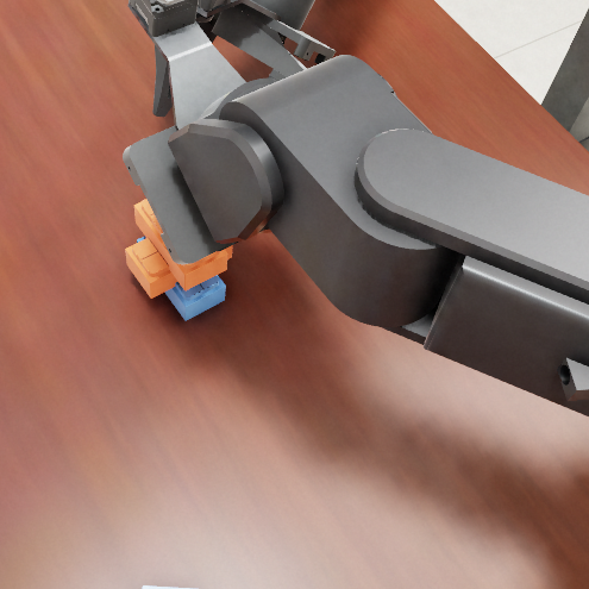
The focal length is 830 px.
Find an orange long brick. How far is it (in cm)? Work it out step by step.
Location: (146, 252)
Endpoints: (133, 244), (166, 290)
Size in pixels = √((166 − 133)² + (290 − 244)²) = 57 px
Real size ≈ 3.7 cm
Distance = focal length × real size / size in pixels = 830 × 3.7 / 57 = 53.9 cm
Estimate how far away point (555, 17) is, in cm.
200.5
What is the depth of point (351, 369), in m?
0.568
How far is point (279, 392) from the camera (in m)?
0.551
